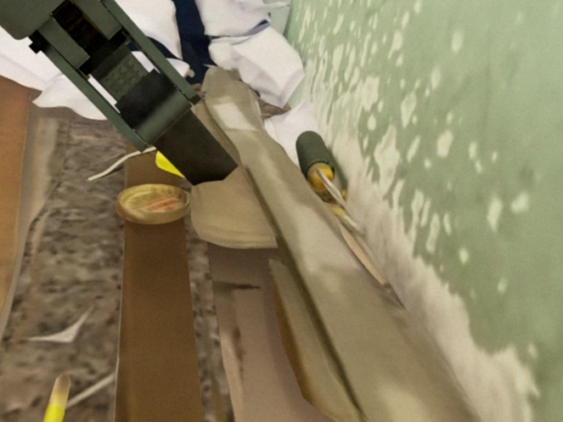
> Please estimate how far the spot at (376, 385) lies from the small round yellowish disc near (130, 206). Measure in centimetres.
~15.3cm
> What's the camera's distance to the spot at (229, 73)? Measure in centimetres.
~46.8cm
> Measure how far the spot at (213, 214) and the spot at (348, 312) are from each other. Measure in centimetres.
~8.1cm
